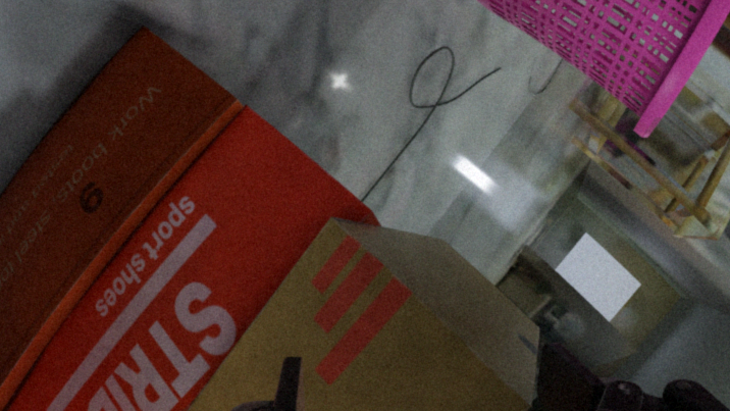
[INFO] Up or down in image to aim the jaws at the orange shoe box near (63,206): Up
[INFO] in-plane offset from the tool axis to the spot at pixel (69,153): 8.7 in to the left; 3.3 in up
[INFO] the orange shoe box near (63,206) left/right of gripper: Left
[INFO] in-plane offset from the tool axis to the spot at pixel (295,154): 2.1 in to the left; 3.0 in up
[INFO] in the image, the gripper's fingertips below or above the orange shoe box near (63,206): Below
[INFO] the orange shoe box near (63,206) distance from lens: 11.2 in
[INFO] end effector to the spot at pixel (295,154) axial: 4.0 in
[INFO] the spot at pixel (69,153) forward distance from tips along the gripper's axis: 5.7 in
